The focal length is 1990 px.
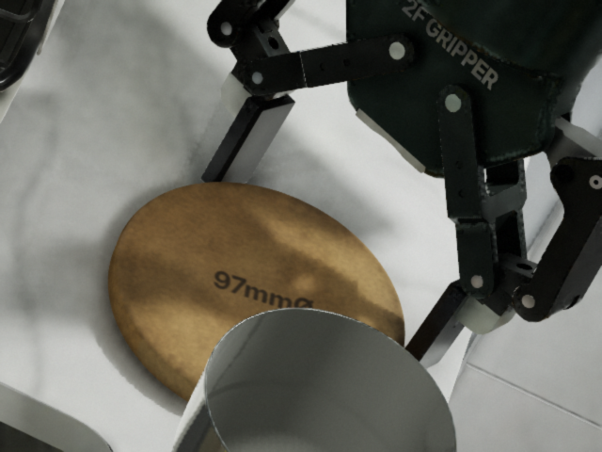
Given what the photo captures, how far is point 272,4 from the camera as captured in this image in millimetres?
673

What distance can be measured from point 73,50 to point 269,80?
0.092 metres

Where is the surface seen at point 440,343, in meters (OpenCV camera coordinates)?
(0.046, 0.038, 0.651)

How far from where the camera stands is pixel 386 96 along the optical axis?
63.2cm

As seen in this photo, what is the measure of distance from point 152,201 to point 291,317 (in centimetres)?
14.6

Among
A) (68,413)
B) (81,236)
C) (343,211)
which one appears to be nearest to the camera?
(68,413)

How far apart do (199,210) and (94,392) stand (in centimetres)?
8.3

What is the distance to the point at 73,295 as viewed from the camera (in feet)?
2.077

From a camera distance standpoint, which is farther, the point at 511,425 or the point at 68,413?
the point at 511,425

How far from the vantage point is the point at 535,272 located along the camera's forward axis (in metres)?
0.614

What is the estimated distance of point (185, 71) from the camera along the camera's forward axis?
726 millimetres

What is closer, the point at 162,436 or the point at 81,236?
the point at 162,436

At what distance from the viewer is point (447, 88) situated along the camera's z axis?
61.5 cm

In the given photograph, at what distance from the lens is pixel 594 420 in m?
1.442

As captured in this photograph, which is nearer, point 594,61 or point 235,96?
point 594,61

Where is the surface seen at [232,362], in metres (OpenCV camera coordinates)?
(-0.018, 0.036, 0.526)

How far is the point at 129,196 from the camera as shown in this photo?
0.672 meters

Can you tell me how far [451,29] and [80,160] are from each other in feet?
0.502

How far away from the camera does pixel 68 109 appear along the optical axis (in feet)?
2.266

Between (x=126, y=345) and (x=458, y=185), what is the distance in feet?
0.379

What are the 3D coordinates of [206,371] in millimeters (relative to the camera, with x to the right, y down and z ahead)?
(-23, 36, 495)

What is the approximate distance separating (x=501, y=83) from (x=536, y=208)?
74.8cm

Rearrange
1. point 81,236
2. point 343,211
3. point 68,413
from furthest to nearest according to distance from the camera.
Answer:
point 343,211 > point 81,236 > point 68,413
